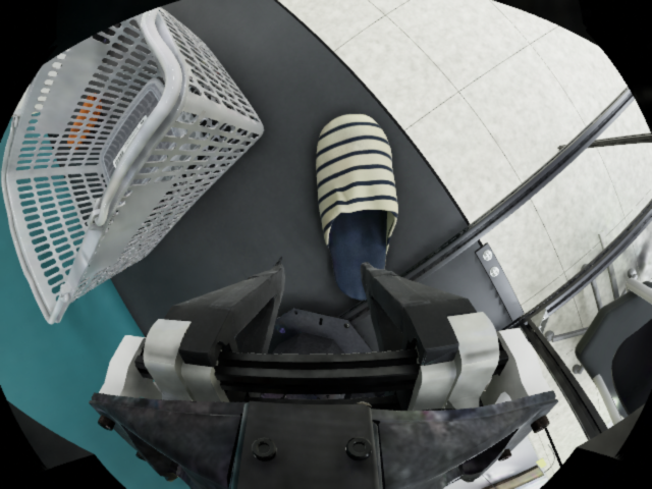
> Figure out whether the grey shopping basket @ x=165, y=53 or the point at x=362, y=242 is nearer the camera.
The grey shopping basket @ x=165, y=53 is nearer the lens.
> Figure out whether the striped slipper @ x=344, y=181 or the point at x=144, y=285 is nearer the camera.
The striped slipper @ x=344, y=181 is nearer the lens.
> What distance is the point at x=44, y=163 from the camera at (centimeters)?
Close to 34.8 centimeters.
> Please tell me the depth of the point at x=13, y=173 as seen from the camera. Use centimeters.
29.1 centimeters from the camera.
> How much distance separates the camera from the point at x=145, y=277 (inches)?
That's 21.2 inches.
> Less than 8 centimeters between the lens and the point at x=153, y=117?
No
